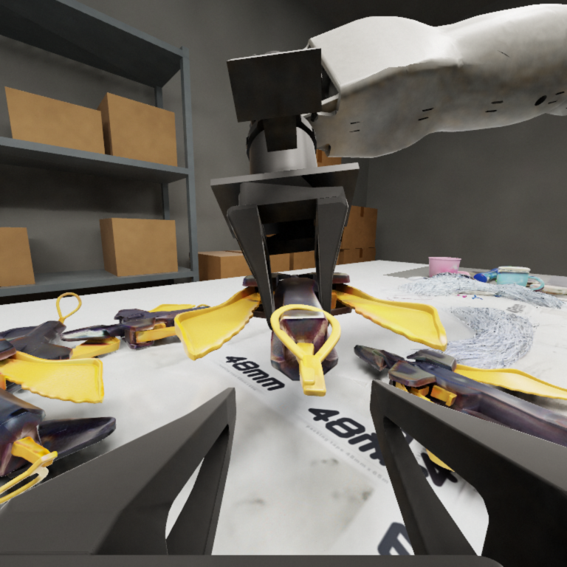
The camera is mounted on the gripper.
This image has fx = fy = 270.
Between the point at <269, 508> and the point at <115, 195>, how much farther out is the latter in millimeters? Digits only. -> 1456
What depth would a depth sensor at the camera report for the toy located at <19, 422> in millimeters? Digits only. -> 158
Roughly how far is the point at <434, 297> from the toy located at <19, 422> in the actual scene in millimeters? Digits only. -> 813
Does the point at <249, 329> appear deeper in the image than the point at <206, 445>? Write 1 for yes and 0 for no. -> 1
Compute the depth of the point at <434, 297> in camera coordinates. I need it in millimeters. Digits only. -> 744
